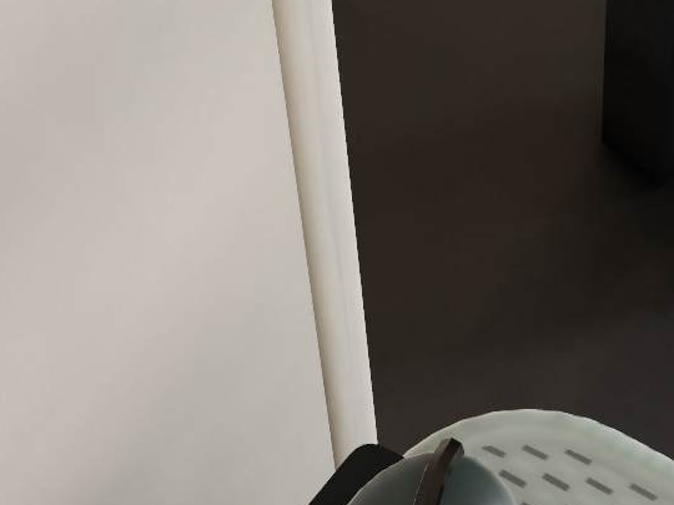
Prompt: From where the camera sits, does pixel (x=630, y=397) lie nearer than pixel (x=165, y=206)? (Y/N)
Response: N

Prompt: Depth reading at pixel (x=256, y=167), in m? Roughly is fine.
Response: 0.7 m

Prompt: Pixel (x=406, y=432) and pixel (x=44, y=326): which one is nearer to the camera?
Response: pixel (x=44, y=326)

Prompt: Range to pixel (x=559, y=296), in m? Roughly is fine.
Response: 1.3 m

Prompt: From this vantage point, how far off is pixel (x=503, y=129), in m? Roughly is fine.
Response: 1.4 m

